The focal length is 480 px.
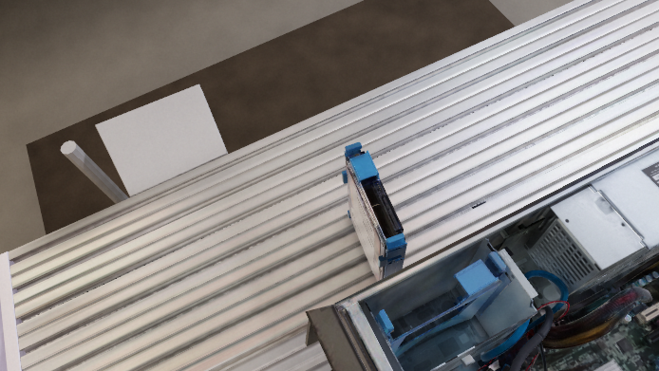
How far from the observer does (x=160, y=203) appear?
633 mm

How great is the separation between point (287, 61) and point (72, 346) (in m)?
1.430

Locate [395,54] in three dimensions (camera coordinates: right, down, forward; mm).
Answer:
(243, -485, 1794)

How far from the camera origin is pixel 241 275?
22.80 inches

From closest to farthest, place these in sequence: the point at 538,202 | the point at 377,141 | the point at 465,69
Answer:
the point at 538,202 < the point at 377,141 < the point at 465,69

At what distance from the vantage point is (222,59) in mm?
1851

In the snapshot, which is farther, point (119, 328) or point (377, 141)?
point (377, 141)

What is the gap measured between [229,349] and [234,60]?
1.482 meters

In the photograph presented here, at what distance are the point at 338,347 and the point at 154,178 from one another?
1.623 ft

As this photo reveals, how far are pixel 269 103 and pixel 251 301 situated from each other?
1.247 m

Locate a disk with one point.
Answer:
(371,202)

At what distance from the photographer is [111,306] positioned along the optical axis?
1.877 feet

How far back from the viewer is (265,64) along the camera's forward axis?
5.959 ft

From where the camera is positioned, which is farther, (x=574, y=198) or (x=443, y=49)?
(x=443, y=49)

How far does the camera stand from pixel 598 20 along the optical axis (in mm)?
728

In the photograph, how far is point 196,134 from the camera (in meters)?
0.780

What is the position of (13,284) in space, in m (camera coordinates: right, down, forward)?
(-0.396, 0.124, 0.594)

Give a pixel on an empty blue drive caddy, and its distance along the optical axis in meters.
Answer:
(476, 294), 0.397 meters

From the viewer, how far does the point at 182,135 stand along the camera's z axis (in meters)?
0.781
